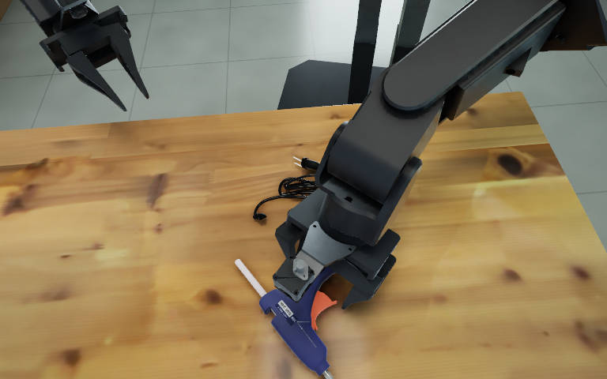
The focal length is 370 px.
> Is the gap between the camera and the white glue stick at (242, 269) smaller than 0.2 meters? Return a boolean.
False
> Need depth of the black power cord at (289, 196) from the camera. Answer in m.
0.494 meters
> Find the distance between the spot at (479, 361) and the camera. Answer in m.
0.392 meters
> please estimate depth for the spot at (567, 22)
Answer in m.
0.299 meters
